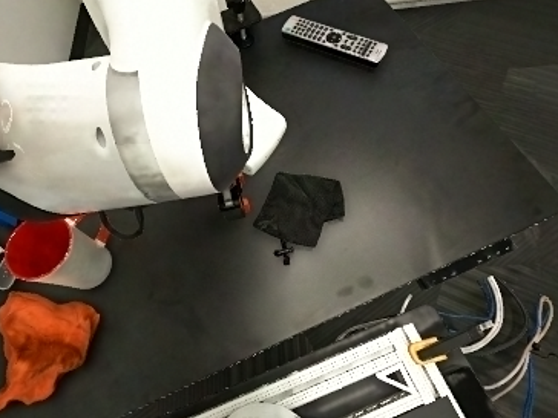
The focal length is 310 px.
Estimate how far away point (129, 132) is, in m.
0.170
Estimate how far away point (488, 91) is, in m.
1.547
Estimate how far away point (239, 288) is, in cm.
46.9
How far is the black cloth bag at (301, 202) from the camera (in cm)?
51.1
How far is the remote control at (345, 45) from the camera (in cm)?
60.0
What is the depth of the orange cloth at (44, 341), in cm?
42.4
